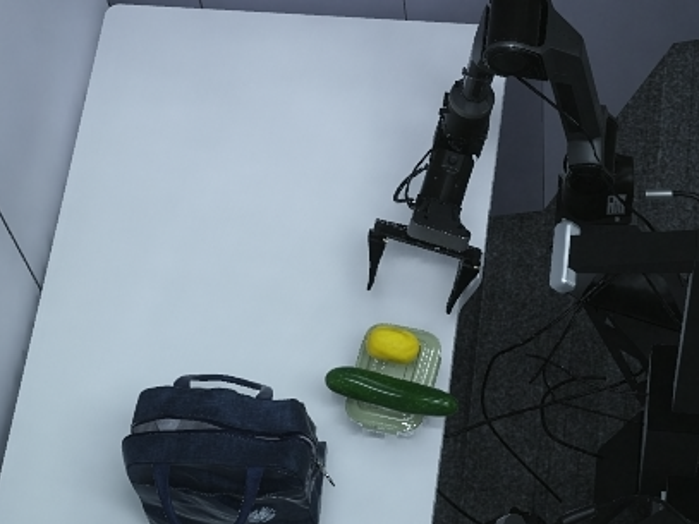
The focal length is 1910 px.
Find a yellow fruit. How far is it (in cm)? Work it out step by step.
Position in the image: (401, 349)
Endpoints: (367, 338), (418, 351)
Size in the image = √((418 - 367)² + (351 - 338)²) = 53 px
Physical size ≈ 6.8 cm
Depth = focal length · physical size / size in the image = 1910 · 6.8 / 53 = 245.1 cm
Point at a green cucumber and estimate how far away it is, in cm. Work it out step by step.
Position in the image: (361, 390)
Endpoints: (326, 376), (457, 410)
Size in the image = √((457 - 326)² + (410 - 376)²) = 135 px
Physical size ≈ 17.2 cm
Depth = focal length · physical size / size in the image = 1910 · 17.2 / 135 = 243.3 cm
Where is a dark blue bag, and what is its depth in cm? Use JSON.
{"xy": [272, 445], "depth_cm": 232.2}
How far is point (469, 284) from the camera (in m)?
2.578
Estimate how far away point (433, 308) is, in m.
2.569
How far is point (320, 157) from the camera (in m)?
2.692
